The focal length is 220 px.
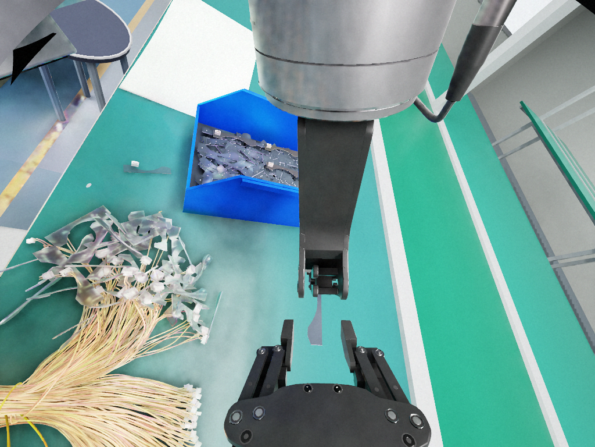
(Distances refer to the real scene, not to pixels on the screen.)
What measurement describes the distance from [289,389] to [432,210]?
22.67 inches

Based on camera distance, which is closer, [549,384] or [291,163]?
[291,163]

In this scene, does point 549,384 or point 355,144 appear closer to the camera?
point 355,144

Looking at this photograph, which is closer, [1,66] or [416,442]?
[1,66]

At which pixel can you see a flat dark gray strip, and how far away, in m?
(126, 168), 0.252 m

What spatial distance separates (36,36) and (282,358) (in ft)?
0.59

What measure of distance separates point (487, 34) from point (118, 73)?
5.533 feet

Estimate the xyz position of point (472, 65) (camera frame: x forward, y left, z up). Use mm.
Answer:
(76, -60, 54)

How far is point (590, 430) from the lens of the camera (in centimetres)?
51.8

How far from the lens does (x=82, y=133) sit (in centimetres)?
99.1

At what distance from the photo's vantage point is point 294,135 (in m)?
0.33

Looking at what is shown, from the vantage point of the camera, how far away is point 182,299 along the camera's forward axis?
219 mm

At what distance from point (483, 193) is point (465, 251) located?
14.51 inches

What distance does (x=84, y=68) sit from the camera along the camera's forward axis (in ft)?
3.63

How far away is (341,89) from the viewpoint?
57 millimetres

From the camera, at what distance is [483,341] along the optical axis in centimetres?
45.2

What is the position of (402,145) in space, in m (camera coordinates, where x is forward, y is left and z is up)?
(0.622, -0.297, 0.220)

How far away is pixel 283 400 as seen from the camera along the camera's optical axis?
0.11m
